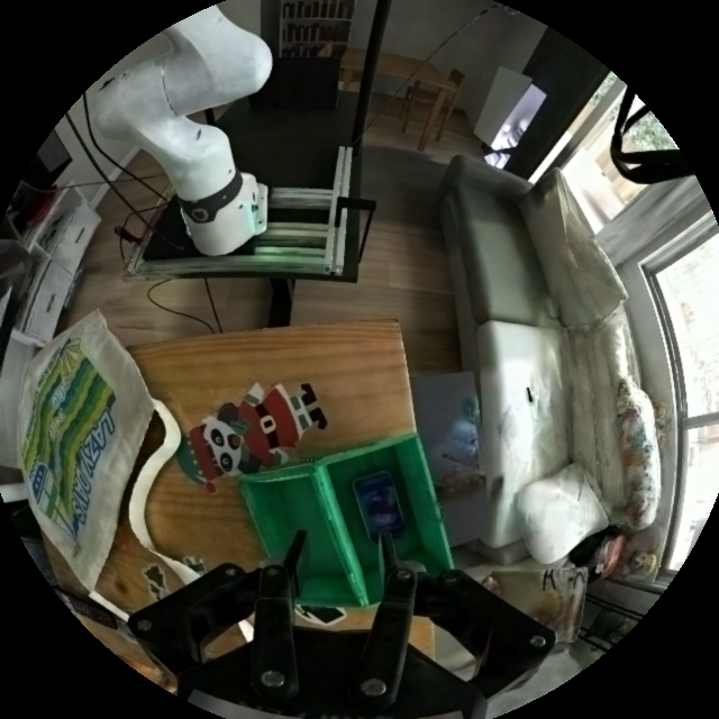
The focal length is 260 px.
Comparing the flowered pillow at (630, 416) with the cream tote bag at (78, 442), the nearer to the camera is the cream tote bag.
Seen from the camera, the white pillow at (567, 500) lies at a depth of 72.5 centimetres.
The surface at (175, 136) and the surface at (243, 83) differ in depth, and the closer of them is the surface at (243, 83).
Given the surface at (103, 424) and the surface at (340, 165), the farther one from the lens is the surface at (340, 165).
The surface at (415, 446) appears at a camera distance of 19.2 centimetres.
The camera sees the surface at (352, 442) at a depth of 24.1 centimetres.
The estimated distance from the white pillow at (567, 500) to the cream tote bag at (78, 442) is 138.0 centimetres.
